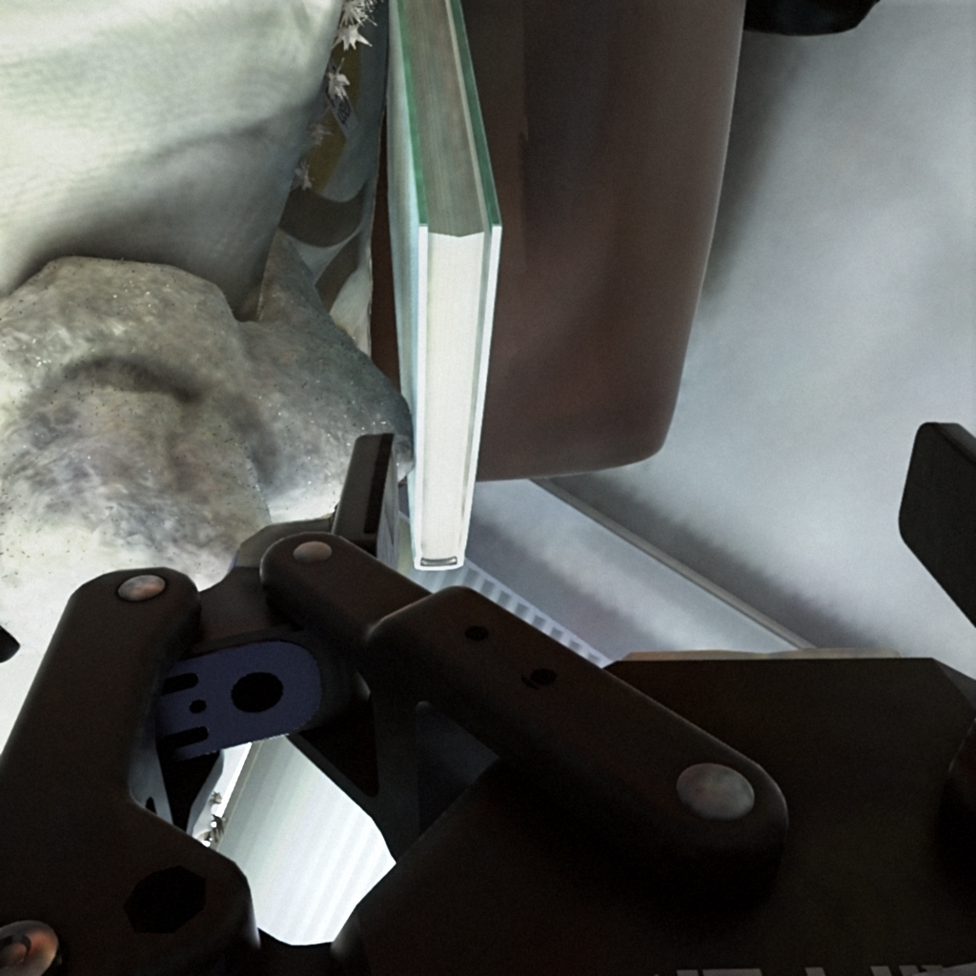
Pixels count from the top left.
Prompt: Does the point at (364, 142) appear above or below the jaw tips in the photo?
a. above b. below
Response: a.

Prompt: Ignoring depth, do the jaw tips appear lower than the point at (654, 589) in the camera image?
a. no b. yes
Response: a.

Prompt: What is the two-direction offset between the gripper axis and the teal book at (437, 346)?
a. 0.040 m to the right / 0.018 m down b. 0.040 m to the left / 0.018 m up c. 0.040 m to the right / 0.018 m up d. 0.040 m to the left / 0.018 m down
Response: d.

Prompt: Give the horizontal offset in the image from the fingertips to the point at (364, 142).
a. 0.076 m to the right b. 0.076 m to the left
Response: b.

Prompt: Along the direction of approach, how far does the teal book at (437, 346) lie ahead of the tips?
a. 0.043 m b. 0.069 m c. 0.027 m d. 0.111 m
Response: d.

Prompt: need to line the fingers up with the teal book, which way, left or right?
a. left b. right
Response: a.

